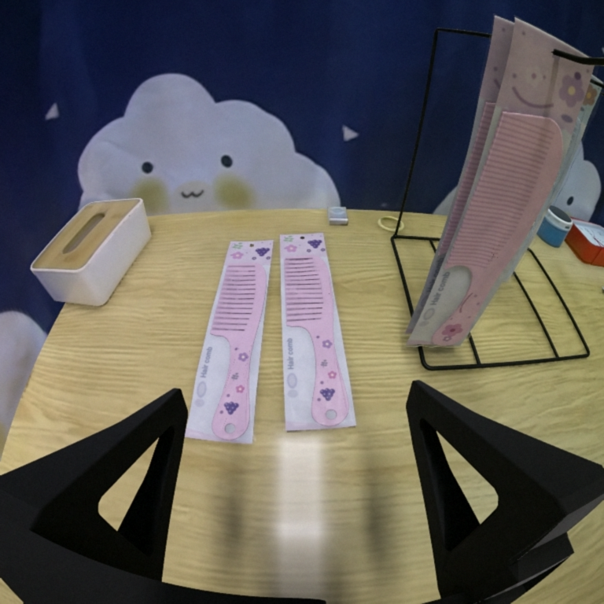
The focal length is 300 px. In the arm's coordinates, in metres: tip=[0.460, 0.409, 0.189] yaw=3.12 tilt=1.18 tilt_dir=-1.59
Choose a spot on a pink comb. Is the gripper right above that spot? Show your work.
Pink comb: at (237, 344)
Spot straight below the gripper: (299, 468)
Error right in the picture ≈ -0.059 m
Error up in the picture ≈ 0.116 m
Picture right, in the arm's axes = (cos(yaw), sin(yaw)) = (cos(3.12), sin(3.12)) = (-1.000, 0.022)
Picture up, in the arm's axes = (-sin(yaw), cos(yaw)) = (-0.022, -1.000)
Move = error right × picture right + error up × picture up = -0.059 × (-1.000, 0.022) + 0.116 × (-0.022, -1.000) = (0.056, -0.117) m
New position = tip + move = (0.460, 0.409) + (0.056, -0.117) = (0.516, 0.292) m
Distance to move = √(0.056² + (-0.117)²) = 0.130 m
Lined up (within 0.02 m)? 0.130 ≥ 0.02, so no
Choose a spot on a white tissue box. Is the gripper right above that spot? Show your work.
White tissue box: at (125, 241)
Spot straight below the gripper: (299, 468)
Error right in the picture ≈ -0.227 m
Error up in the picture ≈ 0.250 m
Picture right, in the arm's axes = (cos(yaw), sin(yaw)) = (cos(3.12), sin(3.12)) = (-1.000, 0.022)
Picture up, in the arm's axes = (-sin(yaw), cos(yaw)) = (-0.022, -1.000)
Move = error right × picture right + error up × picture up = -0.227 × (-1.000, 0.022) + 0.250 × (-0.022, -1.000) = (0.222, -0.255) m
New position = tip + move = (0.460, 0.409) + (0.222, -0.255) = (0.682, 0.154) m
Distance to move = √(0.222² + (-0.255)²) = 0.338 m
Lined up (within 0.02 m)? 0.338 ≥ 0.02, so no
